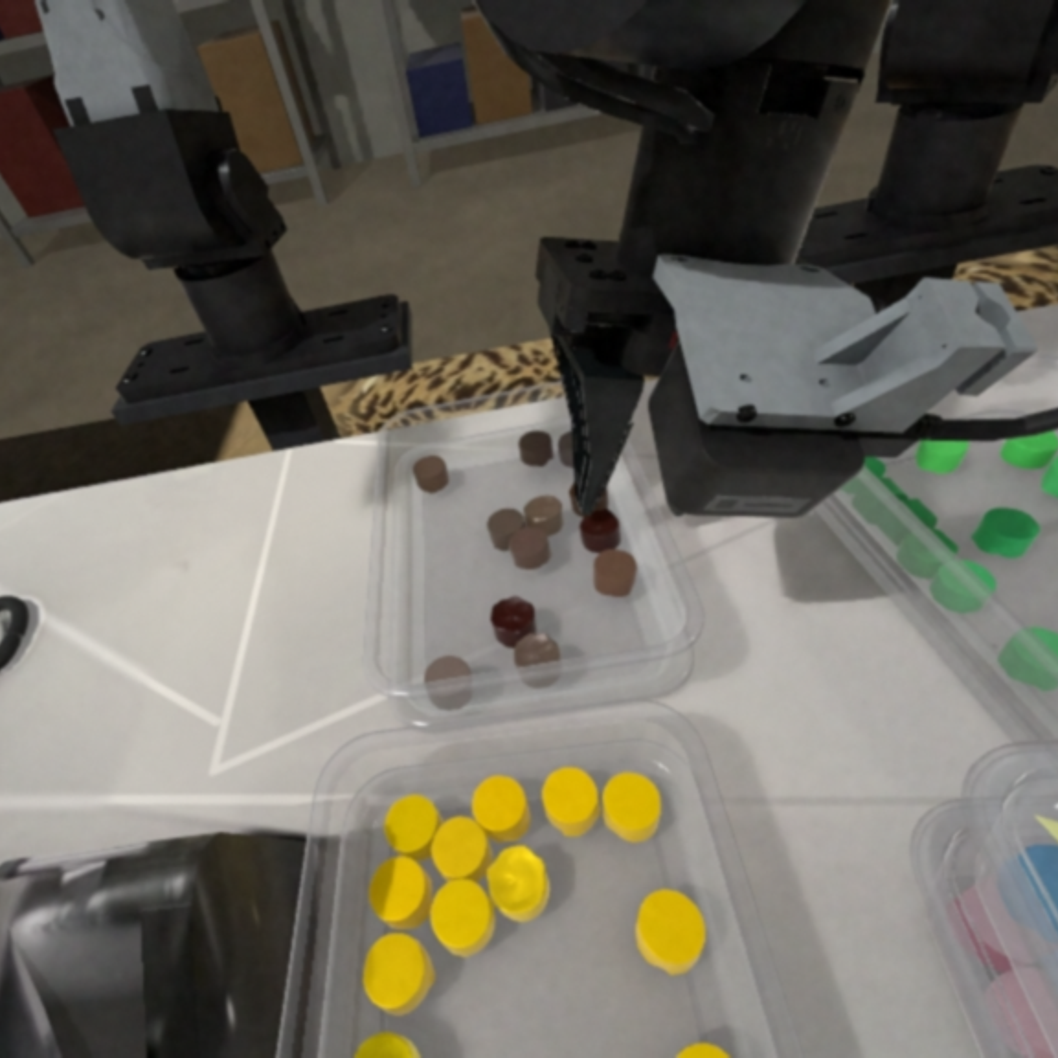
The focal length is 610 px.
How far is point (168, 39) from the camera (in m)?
0.304
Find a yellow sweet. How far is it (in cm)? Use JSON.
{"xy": [680, 935], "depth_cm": 16.2}
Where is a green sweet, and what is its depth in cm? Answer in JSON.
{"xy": [990, 535], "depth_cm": 23.5}
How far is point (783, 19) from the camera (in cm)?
13.3
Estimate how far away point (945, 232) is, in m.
0.382
